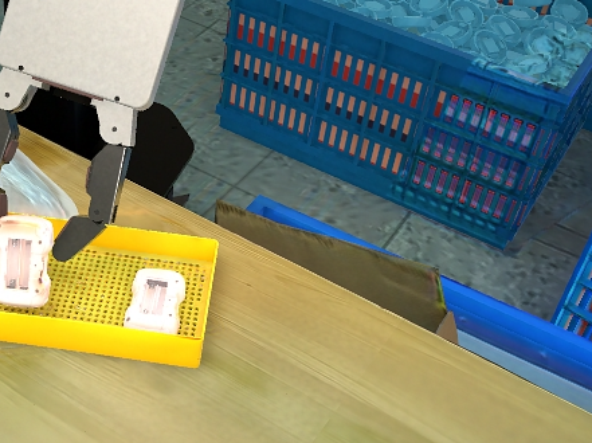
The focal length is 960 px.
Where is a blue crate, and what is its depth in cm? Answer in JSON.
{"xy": [436, 97], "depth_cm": 213.8}
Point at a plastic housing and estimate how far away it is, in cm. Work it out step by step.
Position in the image: (11, 238)
Edge pixels: (20, 307), (25, 214)
Size in the image = √((25 − 20)² + (307 − 214)²) = 93 px
True size ≈ 8.9 cm
Distance from the camera = focal length × true size / size in the image = 960 × 8.9 / 93 = 91.9 cm
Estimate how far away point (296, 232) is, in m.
1.325
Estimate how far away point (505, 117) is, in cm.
207.1
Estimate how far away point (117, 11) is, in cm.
89.6
